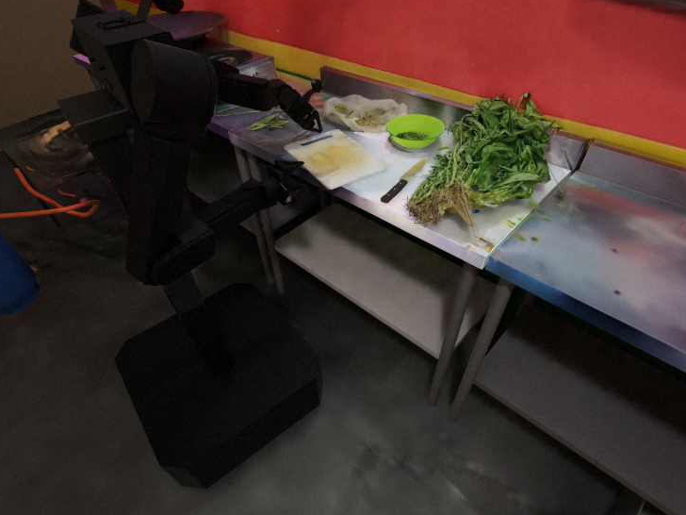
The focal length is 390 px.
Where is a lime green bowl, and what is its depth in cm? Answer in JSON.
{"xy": [432, 131], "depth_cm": 124.6}
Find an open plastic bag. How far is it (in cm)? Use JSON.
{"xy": [353, 107], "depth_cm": 138.8}
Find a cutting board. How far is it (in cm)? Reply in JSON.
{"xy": [339, 151], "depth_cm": 122.4}
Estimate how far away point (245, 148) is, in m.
1.358
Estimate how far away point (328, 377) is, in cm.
163.3
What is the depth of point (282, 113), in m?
1.464
